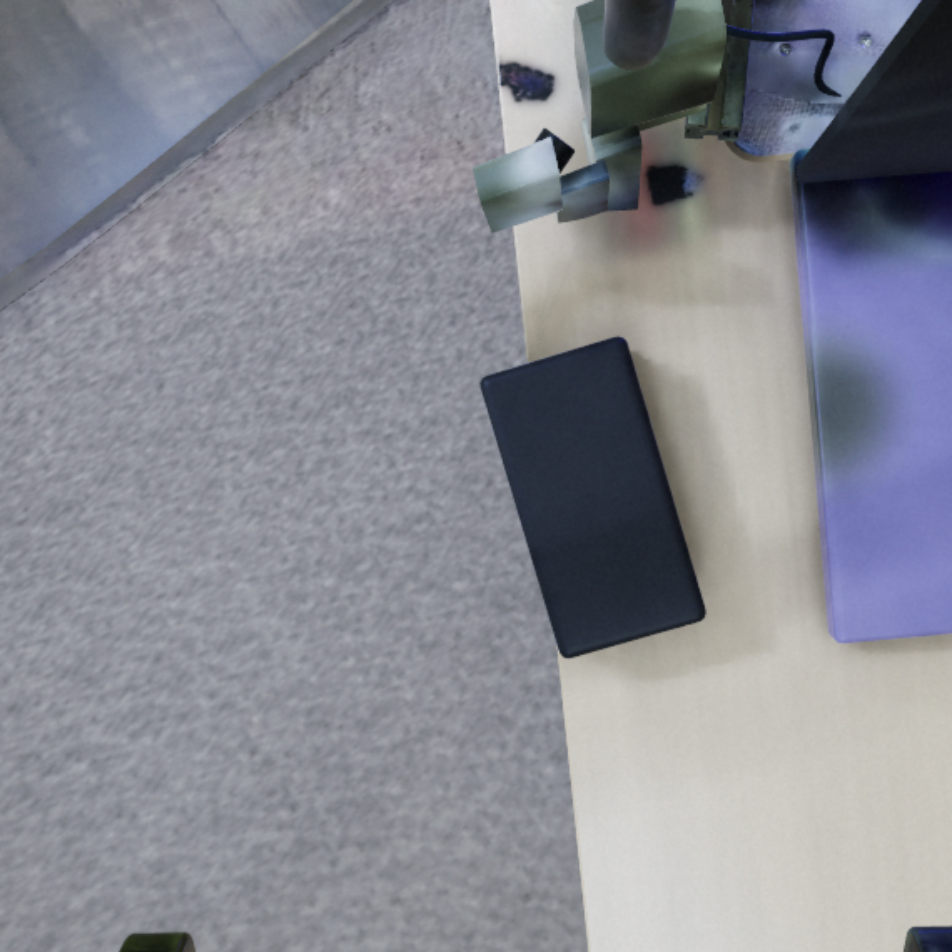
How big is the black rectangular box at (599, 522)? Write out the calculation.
Physical size ≈ 14.4 cm
Endpoints: (551, 355), (634, 640)
Size in the image = √((634 - 551)² + (640 - 355)²) = 297 px
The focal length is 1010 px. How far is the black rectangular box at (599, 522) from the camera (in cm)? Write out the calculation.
Depth = focal length × physical size / size in the image = 1010 × 14.4 / 297 = 49.0 cm
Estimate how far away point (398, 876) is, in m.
1.310
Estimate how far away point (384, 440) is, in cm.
128.0
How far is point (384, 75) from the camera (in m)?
1.259
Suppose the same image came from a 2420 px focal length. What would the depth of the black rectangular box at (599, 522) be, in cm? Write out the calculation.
Depth = focal length × physical size / size in the image = 2420 × 14.4 / 297 = 117.3 cm
